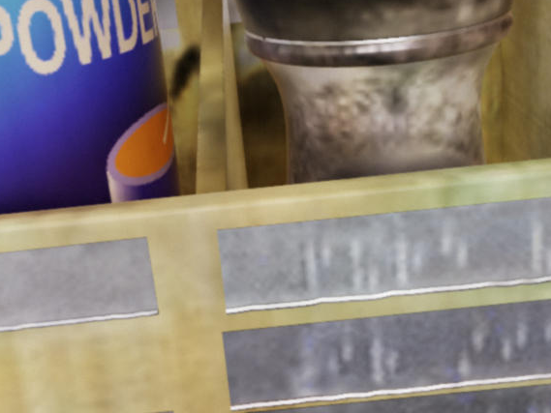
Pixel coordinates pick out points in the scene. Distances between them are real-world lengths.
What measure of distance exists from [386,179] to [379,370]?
35 mm

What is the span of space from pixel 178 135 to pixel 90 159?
0.417ft

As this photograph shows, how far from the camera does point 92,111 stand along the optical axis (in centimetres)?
15.7

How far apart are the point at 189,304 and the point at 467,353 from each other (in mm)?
50

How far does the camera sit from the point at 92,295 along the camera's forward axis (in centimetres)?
14.6

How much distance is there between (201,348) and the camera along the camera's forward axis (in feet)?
0.49

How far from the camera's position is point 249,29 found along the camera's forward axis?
0.15m

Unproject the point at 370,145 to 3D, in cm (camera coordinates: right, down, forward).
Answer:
(1.7, -1.1, 15.1)

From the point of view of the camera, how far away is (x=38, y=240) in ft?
0.47

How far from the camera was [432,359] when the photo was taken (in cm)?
15.3

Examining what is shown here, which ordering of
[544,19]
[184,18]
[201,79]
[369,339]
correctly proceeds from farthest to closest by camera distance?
[184,18] > [544,19] > [201,79] > [369,339]

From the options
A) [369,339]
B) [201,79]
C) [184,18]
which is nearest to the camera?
[369,339]

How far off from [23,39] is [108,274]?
0.140 feet

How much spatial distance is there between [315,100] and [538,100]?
0.12 meters

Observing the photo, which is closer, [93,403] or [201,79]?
[93,403]

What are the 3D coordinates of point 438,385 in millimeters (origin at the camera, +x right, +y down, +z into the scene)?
(29, 32, 154)

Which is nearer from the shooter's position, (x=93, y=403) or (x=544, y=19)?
(x=93, y=403)

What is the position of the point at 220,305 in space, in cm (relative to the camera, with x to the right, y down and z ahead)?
(-0.9, 1.7, 14.8)

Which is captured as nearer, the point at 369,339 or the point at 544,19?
the point at 369,339

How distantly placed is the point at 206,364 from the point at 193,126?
0.14 metres

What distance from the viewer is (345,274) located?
0.481ft

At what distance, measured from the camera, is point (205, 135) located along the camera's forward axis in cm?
17.0

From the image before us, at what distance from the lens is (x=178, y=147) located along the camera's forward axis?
0.940 feet
